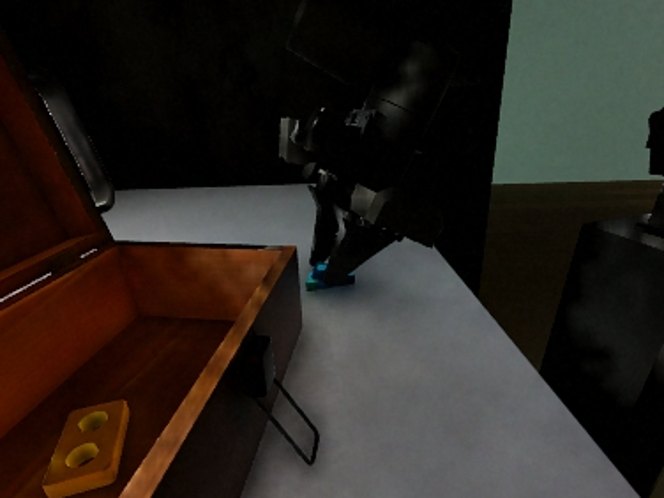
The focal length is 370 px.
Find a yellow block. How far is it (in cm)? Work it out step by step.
Position in the image: (112, 419)
Endpoints: (73, 494), (109, 402)
Apparent span = sqrt((109 - 73)**2 + (494 - 402)**2) = 99 px
True span ~ 4.5 cm
Depth = focal length * true span / apparent span = 370 * 4.5 / 99 = 16.8 cm
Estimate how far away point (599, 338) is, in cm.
50.3
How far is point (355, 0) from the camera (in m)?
0.253
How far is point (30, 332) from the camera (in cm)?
20.2
